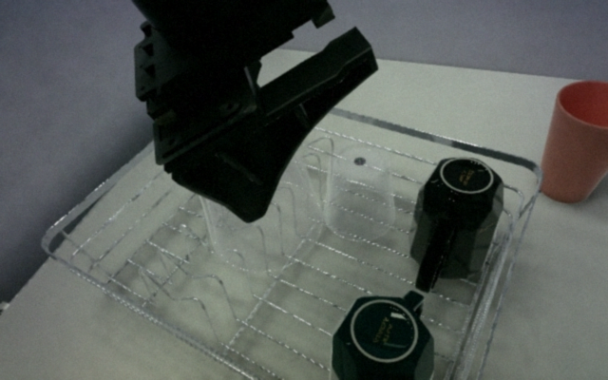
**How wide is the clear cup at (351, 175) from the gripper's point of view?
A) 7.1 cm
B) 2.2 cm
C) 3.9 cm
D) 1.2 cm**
A) 7.1 cm

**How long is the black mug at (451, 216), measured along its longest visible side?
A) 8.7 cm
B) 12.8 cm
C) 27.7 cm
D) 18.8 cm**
B) 12.8 cm

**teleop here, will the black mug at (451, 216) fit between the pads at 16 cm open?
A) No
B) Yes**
B) Yes

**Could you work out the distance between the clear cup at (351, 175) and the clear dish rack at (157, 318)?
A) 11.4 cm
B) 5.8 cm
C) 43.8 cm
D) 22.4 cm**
D) 22.4 cm

